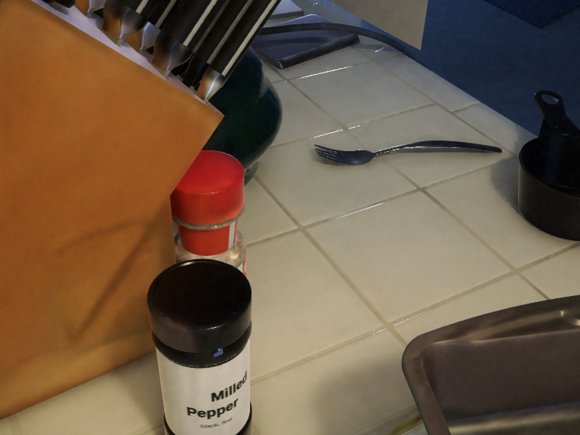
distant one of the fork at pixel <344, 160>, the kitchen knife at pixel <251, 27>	the fork
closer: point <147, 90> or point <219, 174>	point <147, 90>
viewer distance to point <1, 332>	327 millimetres
